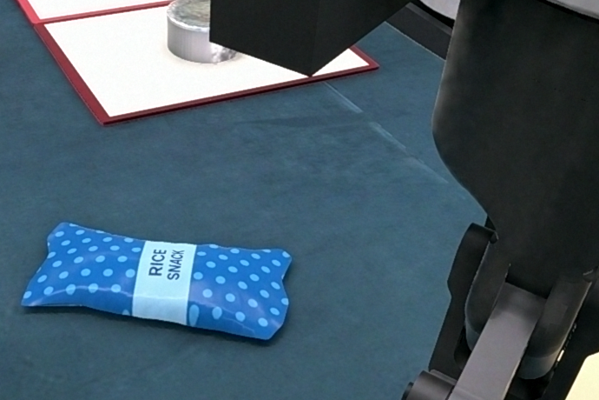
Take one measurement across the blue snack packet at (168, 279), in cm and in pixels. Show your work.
Actual size: about 12.3 cm
Opposite edges: (44, 262), (286, 296)
Apparent size = sqrt((286 - 44)^2 + (296 - 262)^2) = 244 px
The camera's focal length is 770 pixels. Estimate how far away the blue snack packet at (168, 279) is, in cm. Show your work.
Depth = focal length * actual size / apparent size = 770 * 12.3 / 244 = 38.8 cm
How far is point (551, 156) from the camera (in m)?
0.14
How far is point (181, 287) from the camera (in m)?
0.37
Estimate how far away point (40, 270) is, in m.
0.39
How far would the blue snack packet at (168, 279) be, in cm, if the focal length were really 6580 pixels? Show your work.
Depth = focal length * actual size / apparent size = 6580 * 12.3 / 244 = 331.7 cm
